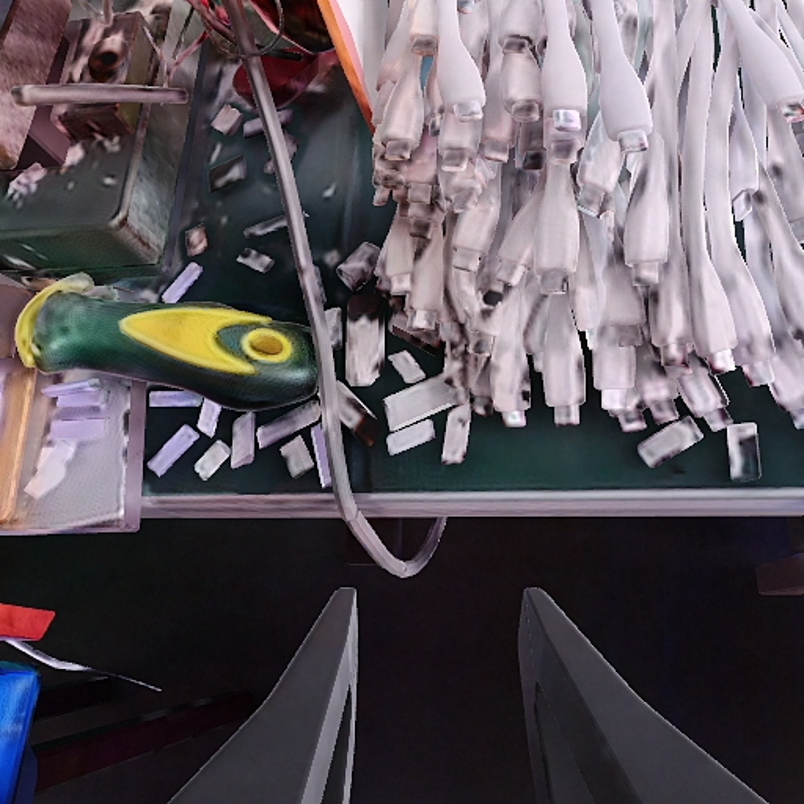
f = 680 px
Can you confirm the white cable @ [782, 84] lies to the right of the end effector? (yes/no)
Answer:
yes
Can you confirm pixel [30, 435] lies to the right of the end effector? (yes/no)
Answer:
no
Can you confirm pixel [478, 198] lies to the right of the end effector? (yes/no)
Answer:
yes
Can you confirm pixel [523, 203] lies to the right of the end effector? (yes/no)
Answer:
yes
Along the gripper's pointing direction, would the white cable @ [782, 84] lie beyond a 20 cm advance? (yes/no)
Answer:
no
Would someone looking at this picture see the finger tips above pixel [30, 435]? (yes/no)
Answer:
no
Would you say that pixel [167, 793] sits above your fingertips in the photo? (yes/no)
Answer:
no
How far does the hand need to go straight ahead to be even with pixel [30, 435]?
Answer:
0.136 m
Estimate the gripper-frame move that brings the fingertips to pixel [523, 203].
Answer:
0.034 m right, then 0.036 m up, then 0.145 m forward
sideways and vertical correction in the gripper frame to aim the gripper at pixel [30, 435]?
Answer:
0.149 m left, then 0.049 m down
